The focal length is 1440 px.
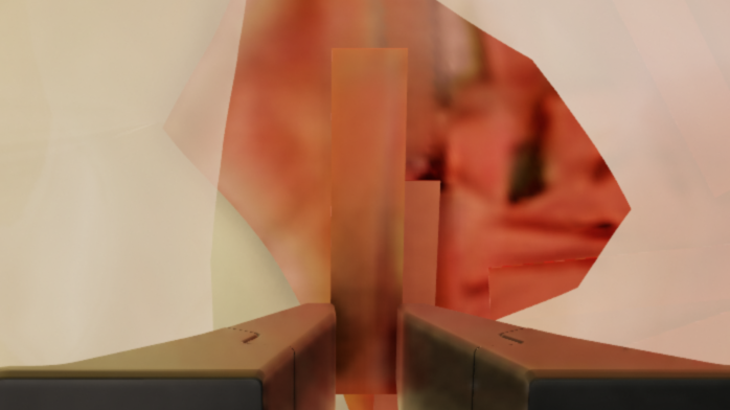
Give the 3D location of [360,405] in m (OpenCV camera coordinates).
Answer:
(-0.001, 0.035, 0.251)

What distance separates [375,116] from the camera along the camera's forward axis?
18.9 cm

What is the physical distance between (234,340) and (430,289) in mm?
95

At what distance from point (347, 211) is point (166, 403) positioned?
7.0 cm

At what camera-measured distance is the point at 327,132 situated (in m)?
0.239

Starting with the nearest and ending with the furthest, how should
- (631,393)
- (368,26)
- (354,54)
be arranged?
(631,393) < (354,54) < (368,26)

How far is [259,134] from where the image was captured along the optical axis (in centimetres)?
23.7

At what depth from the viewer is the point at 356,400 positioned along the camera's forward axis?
9.88 inches

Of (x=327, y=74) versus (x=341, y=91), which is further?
(x=327, y=74)

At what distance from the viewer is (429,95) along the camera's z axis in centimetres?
23.8

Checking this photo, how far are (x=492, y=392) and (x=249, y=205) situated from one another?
107 mm

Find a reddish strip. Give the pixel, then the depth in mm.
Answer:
(377, 172), 191 mm

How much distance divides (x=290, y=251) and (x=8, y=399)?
0.120m

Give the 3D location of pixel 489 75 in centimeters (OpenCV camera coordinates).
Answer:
(2.0, -2.1, 23.7)

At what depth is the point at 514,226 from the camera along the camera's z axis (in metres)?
0.243

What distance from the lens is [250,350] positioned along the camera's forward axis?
0.464 feet

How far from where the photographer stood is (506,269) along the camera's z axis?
0.242 meters

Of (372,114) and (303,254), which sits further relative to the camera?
(303,254)
